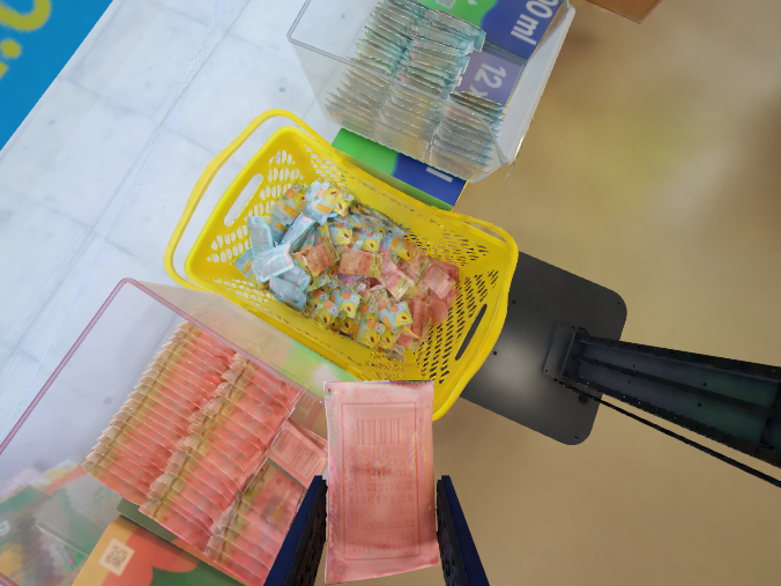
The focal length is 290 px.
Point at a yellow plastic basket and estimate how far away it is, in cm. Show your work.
Position in the image: (488, 331)
Opposite edges: (197, 178), (497, 339)
Apparent size = √((497 - 197)² + (339 - 178)²) = 340 px
True size ≈ 49.3 cm
Distance = focal length × true size / apparent size = 290 × 49.3 / 340 = 42.0 cm
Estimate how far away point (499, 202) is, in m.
1.397
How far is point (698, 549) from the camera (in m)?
1.195
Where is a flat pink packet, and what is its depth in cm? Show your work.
Position in the image: (380, 416)
Opposite edges: (378, 381), (382, 576)
Apparent size = √((382 - 378)² + (576 - 381)²) = 195 px
True size ≈ 8.0 cm
Distance = focal length × true size / apparent size = 290 × 8.0 / 195 = 11.9 cm
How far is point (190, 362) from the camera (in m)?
0.358
